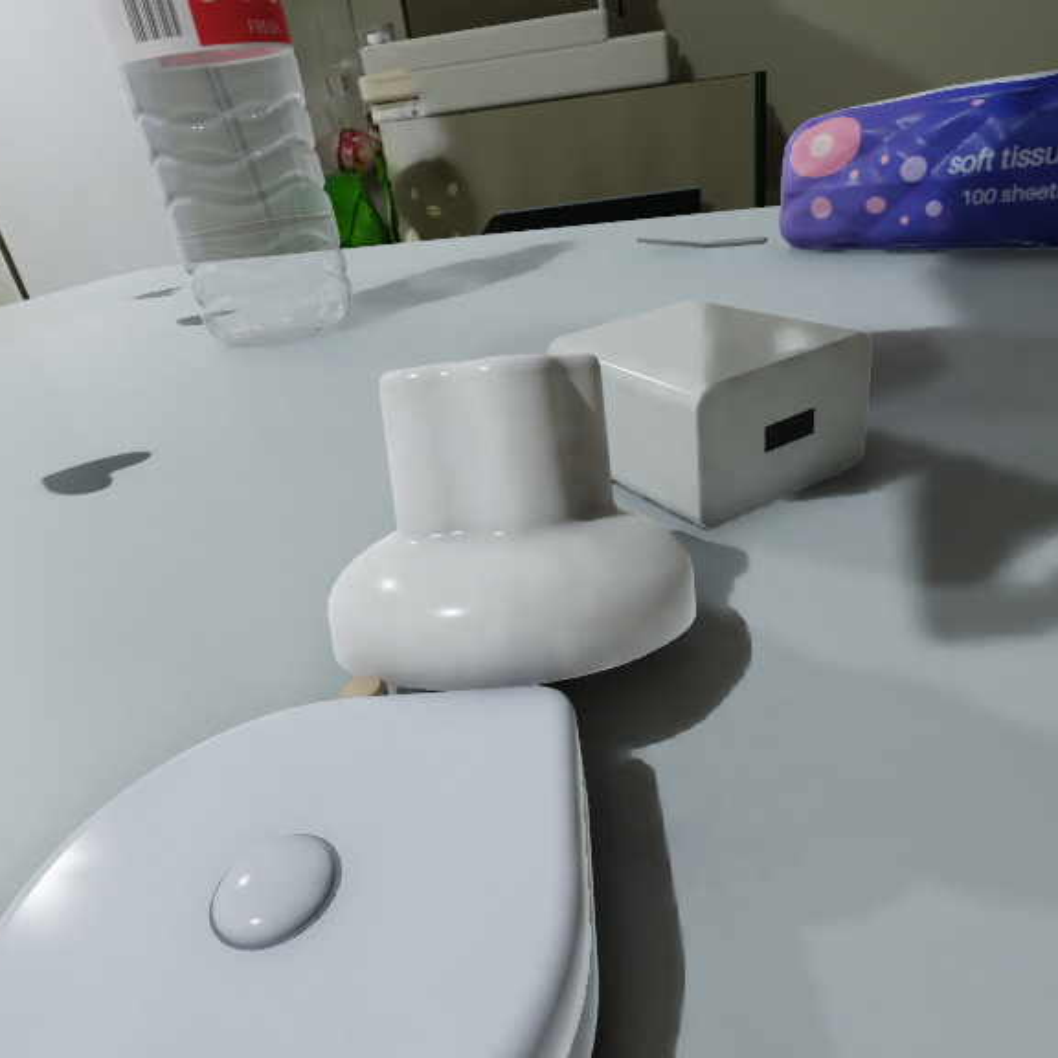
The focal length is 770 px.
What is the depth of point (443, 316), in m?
0.321
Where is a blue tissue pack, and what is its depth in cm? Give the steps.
Position in the image: (847, 182)
Edges: (951, 86), (977, 249)
Size in the image = √((977 - 951)² + (249 - 86)²) = 165 px
True size ≈ 6.2 cm
Distance from the camera = focal length · true size / size in the image = 770 · 6.2 / 165 = 28.9 cm
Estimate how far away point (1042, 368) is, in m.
0.192
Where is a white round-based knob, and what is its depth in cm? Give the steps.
Position in the image: (502, 579)
Edges: (494, 356), (517, 686)
Size in the image = √((517 - 494)² + (686 - 356)²) = 331 px
True size ≈ 3.7 cm
Distance from the camera = focal length · true size / size in the image = 770 · 3.7 / 331 = 8.6 cm
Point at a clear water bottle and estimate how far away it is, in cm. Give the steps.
Position in the image: (237, 259)
Edges: (154, 179), (314, 140)
Size in the image = √((314 - 154)² + (179 - 140)²) = 165 px
True size ≈ 6.1 cm
Distance from the camera = focal length · true size / size in the image = 770 · 6.1 / 165 = 28.5 cm
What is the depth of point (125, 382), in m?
0.287
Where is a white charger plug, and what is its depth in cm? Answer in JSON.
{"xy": [766, 438], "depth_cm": 14.0}
